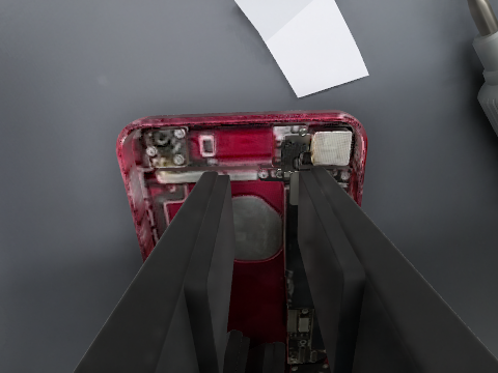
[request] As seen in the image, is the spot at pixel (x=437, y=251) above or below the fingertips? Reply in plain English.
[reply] In the image, the spot at pixel (x=437, y=251) is below the fingertips.
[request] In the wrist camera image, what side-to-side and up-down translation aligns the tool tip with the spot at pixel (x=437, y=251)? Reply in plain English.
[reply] 6.1cm to the right and 2.3cm down in the gripper's own frame.
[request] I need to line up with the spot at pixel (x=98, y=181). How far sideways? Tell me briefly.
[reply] My estimate is 4.9cm to the left.
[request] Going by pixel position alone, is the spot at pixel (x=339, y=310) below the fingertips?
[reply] Yes.
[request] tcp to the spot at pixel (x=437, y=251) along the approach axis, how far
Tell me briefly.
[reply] 0.7cm forward.
